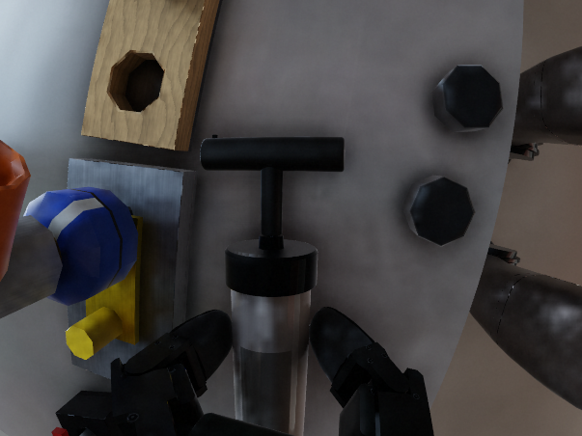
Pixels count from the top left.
Operator: Compared with pixel (400, 251), is the dust cap at (465, 99) farther from the camera? Reply YES or NO.
Robot: NO
Operator: I need to know which of the rack at (133, 46) and pixel (485, 306) is farther from the camera.
Robot: Pixel (485, 306), I'd say.
Operator: What distance separates pixel (260, 241) from the dust cap at (465, 99)? (in m)
Robot: I get 0.11 meters.
Operator: Please tell me the depth of pixel (101, 429) as seen from the camera. (in m)
Robot: That's 0.18 meters.
Operator: I'd like the distance from the camera to pixel (549, 67). (in m)
Robot: It's roughly 0.29 meters from the lens.
Operator: Check if pixel (578, 52) is closer to camera than pixel (225, 354). Reply YES or NO.
Robot: NO
